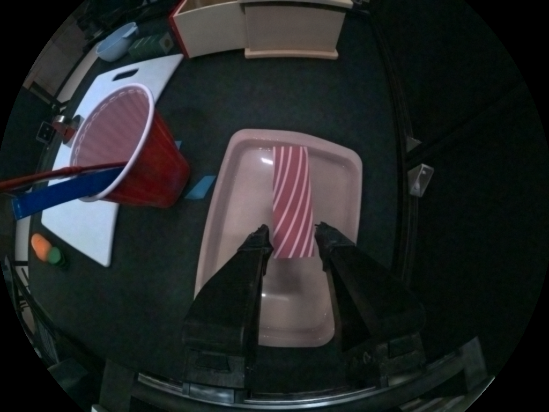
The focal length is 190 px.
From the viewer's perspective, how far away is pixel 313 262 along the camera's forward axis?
18.7 cm

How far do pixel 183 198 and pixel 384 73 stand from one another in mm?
365

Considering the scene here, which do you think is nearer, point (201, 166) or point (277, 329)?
point (277, 329)

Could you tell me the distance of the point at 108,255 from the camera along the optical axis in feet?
0.591

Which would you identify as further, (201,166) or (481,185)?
(201,166)

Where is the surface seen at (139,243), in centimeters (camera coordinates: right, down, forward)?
(-16.3, 4.5, 19.1)

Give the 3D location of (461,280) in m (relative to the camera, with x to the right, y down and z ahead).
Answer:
(0.161, 0.064, 0.101)

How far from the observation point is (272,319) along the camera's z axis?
0.578 ft

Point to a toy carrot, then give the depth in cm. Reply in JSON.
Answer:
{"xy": [62, 257], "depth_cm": 16.8}

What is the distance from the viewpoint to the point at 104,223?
187 millimetres

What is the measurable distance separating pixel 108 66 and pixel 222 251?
0.538m

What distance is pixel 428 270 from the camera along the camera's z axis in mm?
150

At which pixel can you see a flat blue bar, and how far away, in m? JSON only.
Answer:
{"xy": [73, 186], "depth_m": 0.067}

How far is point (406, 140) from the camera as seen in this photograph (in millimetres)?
193

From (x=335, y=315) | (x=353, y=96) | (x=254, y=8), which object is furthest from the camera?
(x=353, y=96)

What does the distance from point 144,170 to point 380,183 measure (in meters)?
0.236

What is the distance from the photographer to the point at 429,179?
0.165 metres

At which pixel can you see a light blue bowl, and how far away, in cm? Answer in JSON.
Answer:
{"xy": [120, 52], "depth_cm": 24.1}

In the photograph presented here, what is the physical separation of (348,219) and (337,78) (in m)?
0.208

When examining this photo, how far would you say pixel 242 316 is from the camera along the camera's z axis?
0.169ft
